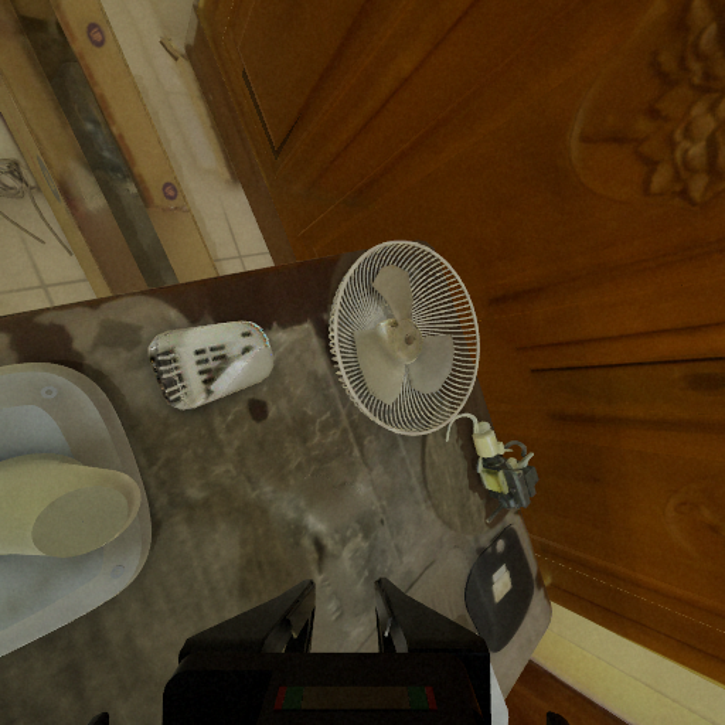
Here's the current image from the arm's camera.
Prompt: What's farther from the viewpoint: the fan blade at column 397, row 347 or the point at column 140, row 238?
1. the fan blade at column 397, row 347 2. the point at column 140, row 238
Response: 2.

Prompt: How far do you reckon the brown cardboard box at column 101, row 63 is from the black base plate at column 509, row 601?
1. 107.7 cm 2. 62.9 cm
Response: 1.

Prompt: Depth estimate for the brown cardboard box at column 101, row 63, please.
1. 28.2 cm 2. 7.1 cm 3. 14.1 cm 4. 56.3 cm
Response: 4.

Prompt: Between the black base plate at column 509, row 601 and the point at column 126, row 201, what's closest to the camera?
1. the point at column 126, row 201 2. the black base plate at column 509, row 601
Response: 2.

